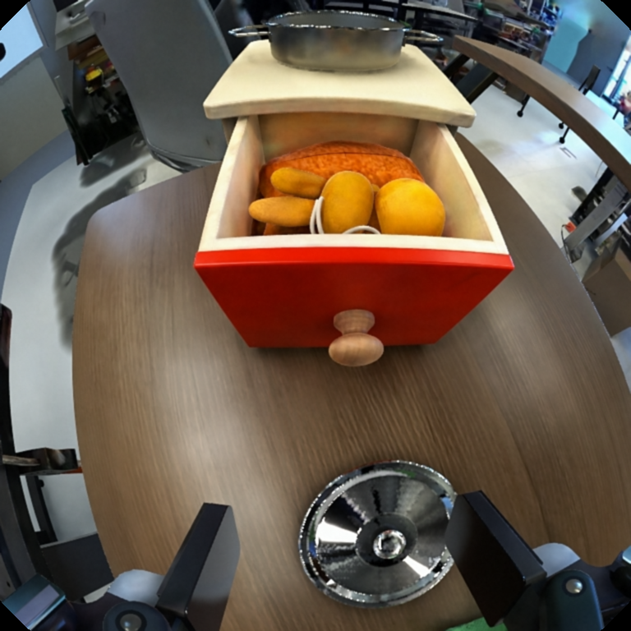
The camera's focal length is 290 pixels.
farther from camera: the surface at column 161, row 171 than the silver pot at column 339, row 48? Yes
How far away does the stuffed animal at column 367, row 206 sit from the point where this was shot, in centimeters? 11.1 centimeters
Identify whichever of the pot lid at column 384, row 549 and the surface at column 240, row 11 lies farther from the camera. The surface at column 240, row 11
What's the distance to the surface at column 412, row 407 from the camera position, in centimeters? 16.3 centimeters
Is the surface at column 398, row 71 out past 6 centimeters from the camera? Yes
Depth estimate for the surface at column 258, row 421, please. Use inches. 6.3 inches
